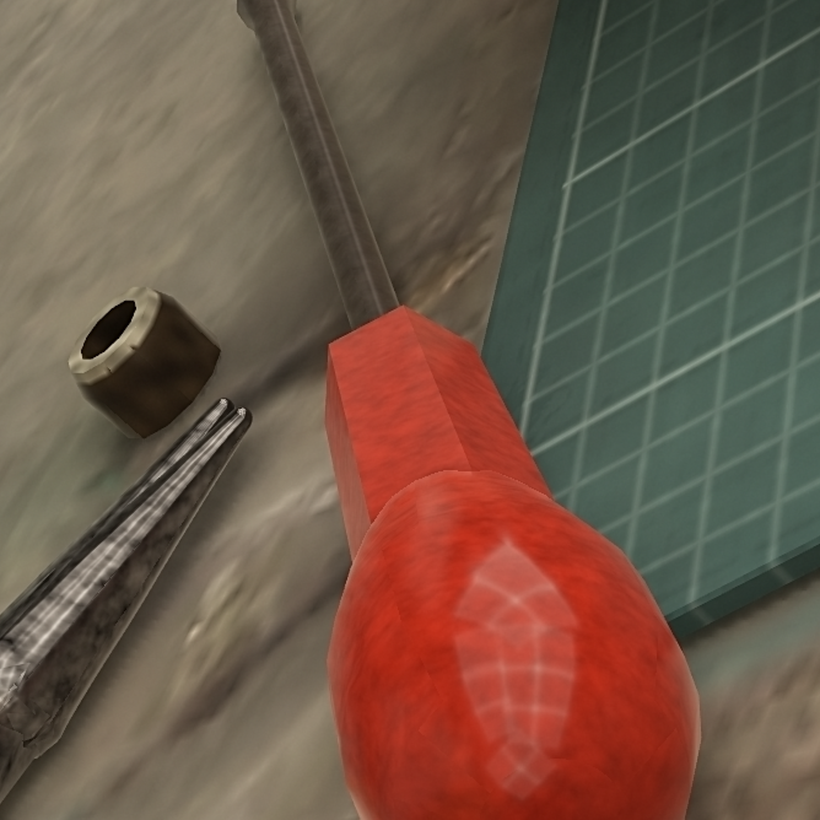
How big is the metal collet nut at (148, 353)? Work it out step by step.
Physical size ≈ 1.9 cm
Edge pixels: (97, 410), (187, 310)
Size in the image = √((187 - 97)² + (410 - 310)²) = 135 px
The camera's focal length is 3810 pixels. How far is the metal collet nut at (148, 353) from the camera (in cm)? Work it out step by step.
Depth = focal length · physical size / size in the image = 3810 · 1.9 / 135 = 53.6 cm
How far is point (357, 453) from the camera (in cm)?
41.7
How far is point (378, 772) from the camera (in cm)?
35.7
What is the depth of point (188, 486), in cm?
49.4
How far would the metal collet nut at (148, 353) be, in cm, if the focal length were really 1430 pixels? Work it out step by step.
Depth = focal length · physical size / size in the image = 1430 · 1.9 / 135 = 20.1 cm
